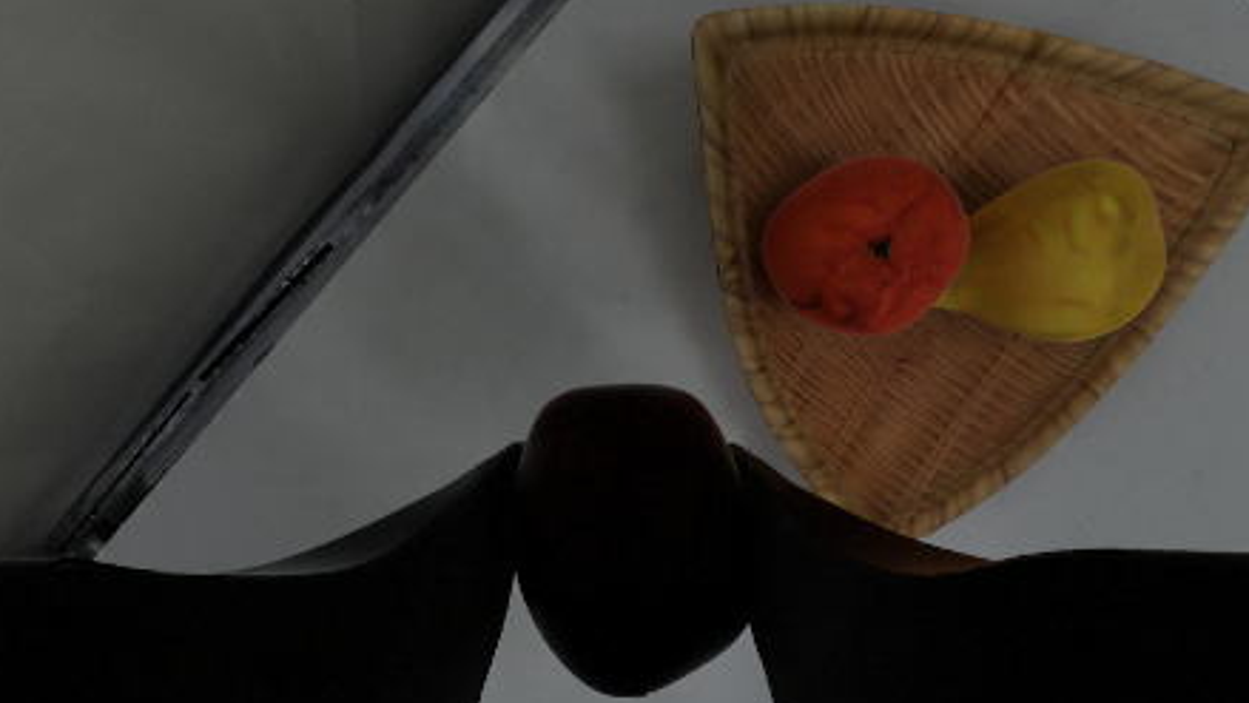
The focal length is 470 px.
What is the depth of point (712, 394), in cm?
25.1
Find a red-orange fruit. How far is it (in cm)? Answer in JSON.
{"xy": [837, 266], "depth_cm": 15.6}
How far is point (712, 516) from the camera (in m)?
0.100
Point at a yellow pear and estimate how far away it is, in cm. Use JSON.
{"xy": [1102, 223], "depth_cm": 15.3}
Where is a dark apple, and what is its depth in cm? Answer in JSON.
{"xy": [627, 619], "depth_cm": 9.4}
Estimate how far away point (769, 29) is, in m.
0.164
